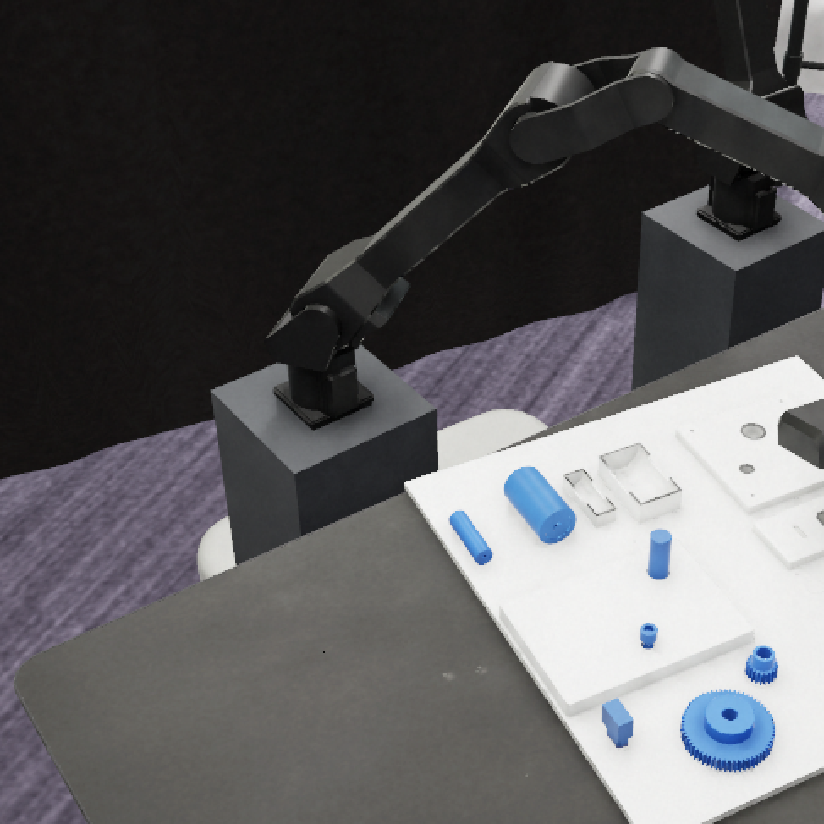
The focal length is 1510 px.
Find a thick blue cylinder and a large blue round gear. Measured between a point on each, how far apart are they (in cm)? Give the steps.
Thick blue cylinder: at (521, 494), depth ≈ 115.7 cm
Large blue round gear: at (730, 743), depth ≈ 98.8 cm
Difference across the image ≈ 20.4 cm
Depth difference = 115.7 - 98.8 = 16.9 cm
Straight-line distance = sqrt(difference across the image^2 + depth difference^2) = sqrt(20.4^2 + 16.9^2) = 26.5 cm
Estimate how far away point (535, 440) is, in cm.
125.3
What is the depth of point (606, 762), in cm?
98.7
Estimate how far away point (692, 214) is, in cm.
157.6
